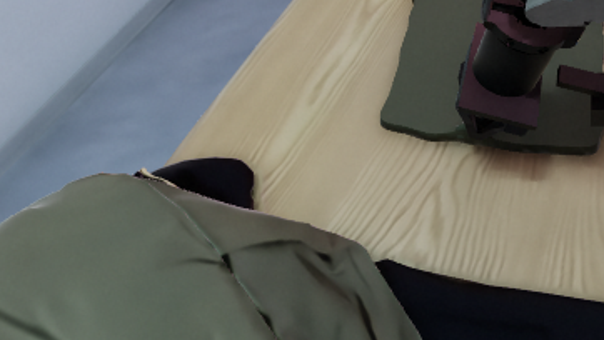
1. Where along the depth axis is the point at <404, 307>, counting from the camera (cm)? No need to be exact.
Roughly 43 cm from the viewpoint.
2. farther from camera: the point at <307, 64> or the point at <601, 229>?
Looks like the point at <307, 64>.
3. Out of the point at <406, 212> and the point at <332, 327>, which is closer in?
The point at <332, 327>, I think.
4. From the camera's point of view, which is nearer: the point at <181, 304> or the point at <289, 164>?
It's the point at <181, 304>.
